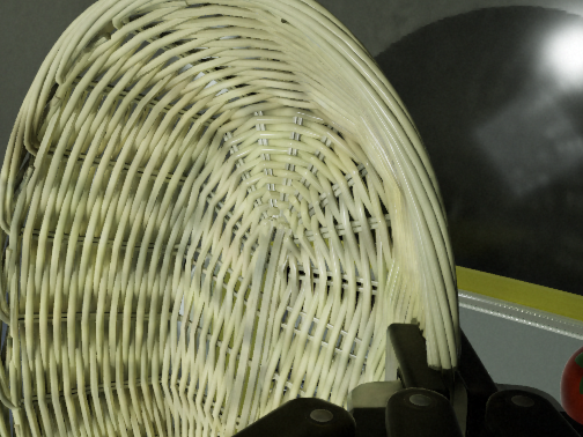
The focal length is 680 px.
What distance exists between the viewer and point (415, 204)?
0.446ft

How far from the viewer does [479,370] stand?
140mm

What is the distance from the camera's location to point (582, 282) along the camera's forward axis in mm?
275

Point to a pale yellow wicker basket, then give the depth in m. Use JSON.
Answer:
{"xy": [101, 356], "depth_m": 0.256}

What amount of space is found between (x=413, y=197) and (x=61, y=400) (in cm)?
18.0

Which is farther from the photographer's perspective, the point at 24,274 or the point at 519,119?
the point at 519,119

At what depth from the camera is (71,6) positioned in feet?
1.349

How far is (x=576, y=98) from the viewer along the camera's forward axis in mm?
264

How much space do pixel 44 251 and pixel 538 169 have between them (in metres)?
0.192

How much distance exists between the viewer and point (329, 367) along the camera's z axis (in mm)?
218

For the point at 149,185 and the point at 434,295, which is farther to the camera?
the point at 149,185

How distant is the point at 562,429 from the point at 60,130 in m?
0.163

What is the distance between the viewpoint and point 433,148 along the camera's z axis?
0.299 m

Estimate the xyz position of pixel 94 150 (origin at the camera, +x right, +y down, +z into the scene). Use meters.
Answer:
(-0.063, -0.022, 0.215)

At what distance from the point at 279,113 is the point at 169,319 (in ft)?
0.314

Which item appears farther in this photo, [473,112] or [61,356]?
[473,112]

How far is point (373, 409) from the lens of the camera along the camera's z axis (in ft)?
0.425

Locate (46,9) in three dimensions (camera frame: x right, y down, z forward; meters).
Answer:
(-0.154, -0.131, 0.424)
